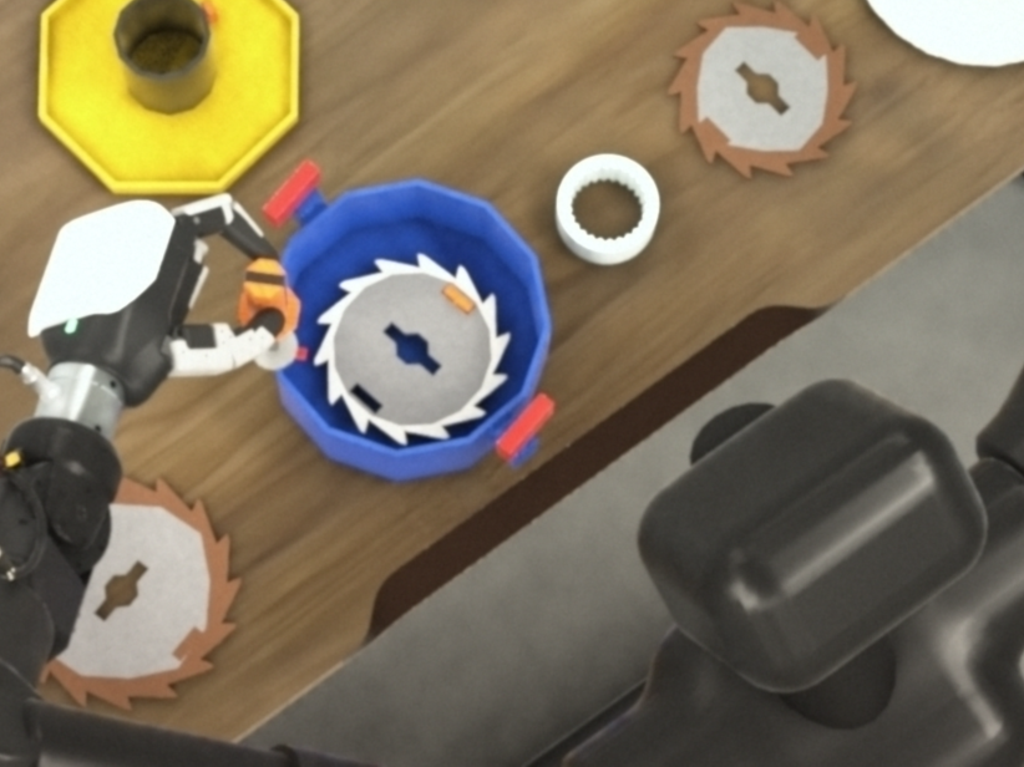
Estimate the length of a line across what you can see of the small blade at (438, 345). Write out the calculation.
Actual size ≈ 13.1 cm
Opposite edges: (315, 363), (509, 336)
Size in the image = sqrt((509 - 315)^2 + (363 - 336)^2) = 196 px
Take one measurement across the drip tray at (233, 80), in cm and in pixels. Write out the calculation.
Actual size ≈ 17.7 cm
Opposite edges: (41, 69), (297, 69)
Size in the image = 297 - 41 = 256 px
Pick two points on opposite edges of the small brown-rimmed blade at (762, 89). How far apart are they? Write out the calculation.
Actual size ≈ 13.1 cm
Opposite edges: (667, 95), (857, 84)
Size in the image = sqrt((857 - 667)^2 + (95 - 84)^2) = 190 px
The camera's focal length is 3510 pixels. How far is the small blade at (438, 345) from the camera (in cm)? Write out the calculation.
Depth = focal length * actual size / size in the image = 3510 * 13.1 / 196 = 234.6 cm
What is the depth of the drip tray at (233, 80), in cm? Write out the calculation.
Depth = focal length * actual size / size in the image = 3510 * 17.7 / 256 = 242.7 cm
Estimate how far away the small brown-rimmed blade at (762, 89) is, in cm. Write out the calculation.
Depth = focal length * actual size / size in the image = 3510 * 13.1 / 190 = 242.0 cm
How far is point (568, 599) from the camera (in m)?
3.105
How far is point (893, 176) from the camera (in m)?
2.415
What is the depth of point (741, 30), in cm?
243.7
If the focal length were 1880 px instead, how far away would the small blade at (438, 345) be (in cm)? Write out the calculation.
Depth = focal length * actual size / size in the image = 1880 * 13.1 / 196 = 125.7 cm
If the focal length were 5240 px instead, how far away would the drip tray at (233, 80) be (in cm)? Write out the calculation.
Depth = focal length * actual size / size in the image = 5240 * 17.7 / 256 = 362.3 cm
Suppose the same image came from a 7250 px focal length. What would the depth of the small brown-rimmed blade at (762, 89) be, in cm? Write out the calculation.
Depth = focal length * actual size / size in the image = 7250 * 13.1 / 190 = 499.9 cm
